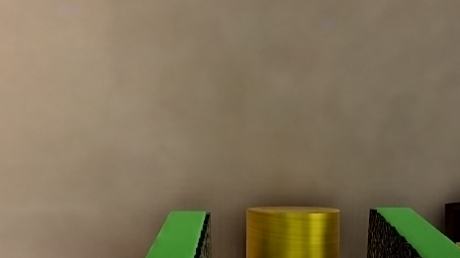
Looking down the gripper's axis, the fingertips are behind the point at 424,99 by 1.5 centimetres.
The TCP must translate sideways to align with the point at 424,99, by 3.4 centimetres to the right.
